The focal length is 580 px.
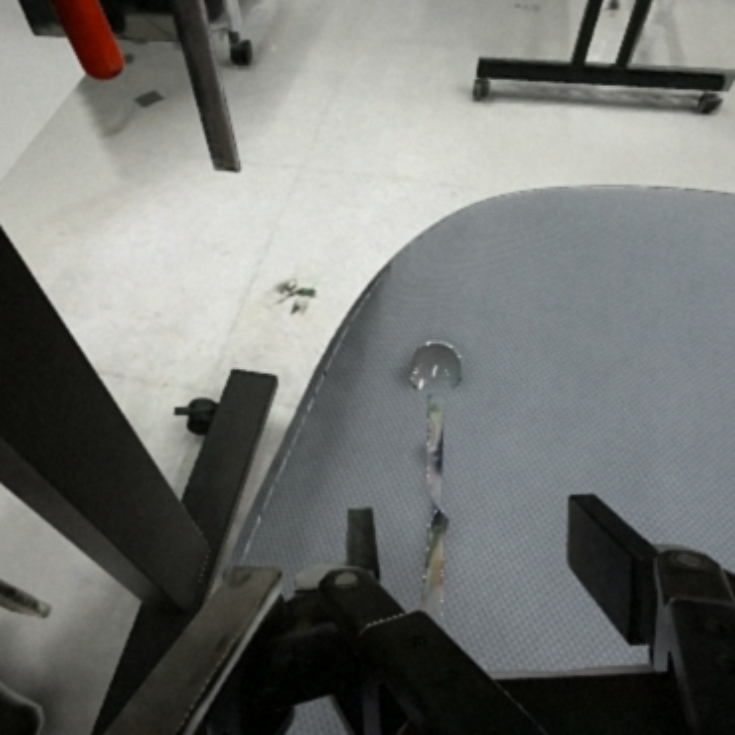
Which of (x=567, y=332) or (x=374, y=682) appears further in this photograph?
(x=567, y=332)

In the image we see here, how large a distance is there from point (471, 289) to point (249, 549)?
0.176 m

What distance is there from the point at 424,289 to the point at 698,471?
0.522 feet

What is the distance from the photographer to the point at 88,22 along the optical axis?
0.297 metres

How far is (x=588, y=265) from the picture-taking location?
32.2cm

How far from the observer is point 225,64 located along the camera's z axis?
63.89 inches

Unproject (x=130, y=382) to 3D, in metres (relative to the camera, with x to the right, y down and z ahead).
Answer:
(-0.404, 0.027, 0.963)

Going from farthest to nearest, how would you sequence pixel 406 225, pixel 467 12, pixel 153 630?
pixel 467 12 > pixel 406 225 > pixel 153 630

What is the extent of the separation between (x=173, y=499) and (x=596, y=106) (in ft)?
4.631

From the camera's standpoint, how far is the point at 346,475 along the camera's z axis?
255 mm

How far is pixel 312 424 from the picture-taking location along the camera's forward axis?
286mm

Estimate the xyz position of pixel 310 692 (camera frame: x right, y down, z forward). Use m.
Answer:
(-0.011, 0.064, 0.109)

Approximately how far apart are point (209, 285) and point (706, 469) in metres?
0.982

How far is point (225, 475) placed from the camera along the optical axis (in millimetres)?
744

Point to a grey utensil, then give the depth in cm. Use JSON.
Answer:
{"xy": [438, 543], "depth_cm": 22.7}

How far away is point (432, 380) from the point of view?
28.1cm

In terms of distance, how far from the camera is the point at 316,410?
29.2 cm
